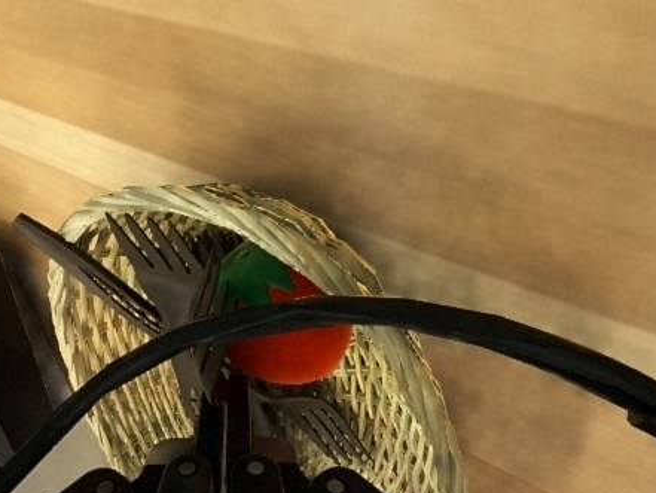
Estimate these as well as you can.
Operator: 4 in — is the surface at (21, 24) closer than that to the camera? (yes/no)
Robot: No
Operator: For this image, determine the depth of the surface at (583, 392).
Robot: 6.9 in
Operator: If I'm looking through this camera, how far away is the surface at (222, 377)?
Robot: 6.3 in
Operator: How far does the camera sit from the surface at (451, 267)?
Robot: 6.7 in
Operator: In terms of distance to the camera, which is greater: the surface at (497, 282) or the surface at (5, 58)?
Robot: The surface at (5, 58)
Operator: Distance of the surface at (566, 408) from the lens?
Robot: 7.1 in
